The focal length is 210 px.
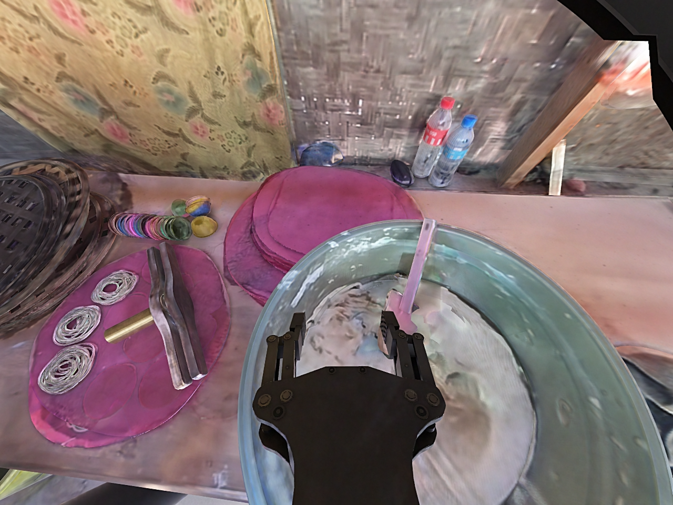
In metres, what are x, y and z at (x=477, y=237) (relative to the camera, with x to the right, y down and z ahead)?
(0.214, -0.023, 0.325)

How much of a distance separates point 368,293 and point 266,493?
306 mm

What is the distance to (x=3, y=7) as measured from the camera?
407 millimetres

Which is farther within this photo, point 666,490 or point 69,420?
point 69,420

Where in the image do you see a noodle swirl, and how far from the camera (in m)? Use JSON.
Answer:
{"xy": [79, 351], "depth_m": 0.403}

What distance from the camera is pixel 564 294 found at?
277mm

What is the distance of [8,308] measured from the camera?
40.1 cm

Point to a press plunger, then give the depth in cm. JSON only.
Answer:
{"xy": [193, 350], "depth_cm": 37.2}

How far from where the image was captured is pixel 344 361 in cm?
36.5

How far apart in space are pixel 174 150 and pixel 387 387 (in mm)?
829

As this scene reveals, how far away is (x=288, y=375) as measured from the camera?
117 mm

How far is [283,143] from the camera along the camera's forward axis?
2.093ft

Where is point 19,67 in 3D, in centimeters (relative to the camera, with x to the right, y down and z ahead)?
(-71.2, -41.5, 48.1)

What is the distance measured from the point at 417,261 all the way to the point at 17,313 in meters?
0.747

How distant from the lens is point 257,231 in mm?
516

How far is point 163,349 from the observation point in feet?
1.354

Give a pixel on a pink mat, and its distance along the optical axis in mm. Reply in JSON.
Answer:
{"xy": [256, 278], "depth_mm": 480}

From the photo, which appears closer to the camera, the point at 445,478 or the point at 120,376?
the point at 445,478

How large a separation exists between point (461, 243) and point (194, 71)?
66.3 centimetres

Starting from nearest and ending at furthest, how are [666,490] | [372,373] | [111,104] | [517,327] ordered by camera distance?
[372,373] < [666,490] < [517,327] < [111,104]
